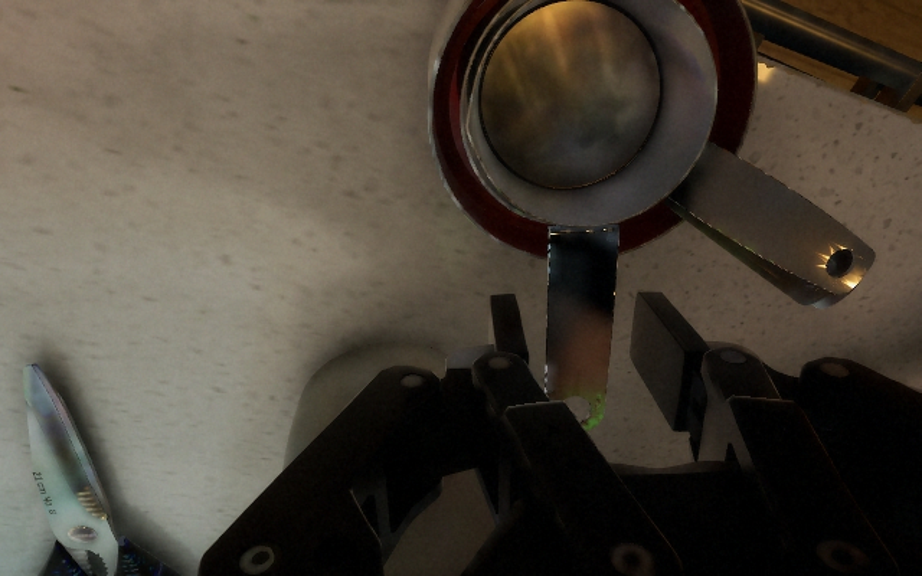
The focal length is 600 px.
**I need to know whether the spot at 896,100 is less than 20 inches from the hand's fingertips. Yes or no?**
yes

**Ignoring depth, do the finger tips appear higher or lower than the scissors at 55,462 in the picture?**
higher

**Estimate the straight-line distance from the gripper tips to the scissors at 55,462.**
8.4 inches

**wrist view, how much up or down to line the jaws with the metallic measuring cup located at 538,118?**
up by 2.2 inches

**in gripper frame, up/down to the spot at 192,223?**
up by 0.7 inches

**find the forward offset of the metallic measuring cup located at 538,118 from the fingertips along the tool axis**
0.5 inches

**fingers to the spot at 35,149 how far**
6.6 inches

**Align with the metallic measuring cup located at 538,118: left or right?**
left

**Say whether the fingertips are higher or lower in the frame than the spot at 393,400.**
higher

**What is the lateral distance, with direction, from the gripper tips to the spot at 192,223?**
left by 4.8 inches

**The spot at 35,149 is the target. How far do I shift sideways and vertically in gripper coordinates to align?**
left by 6.2 inches, up by 1.8 inches

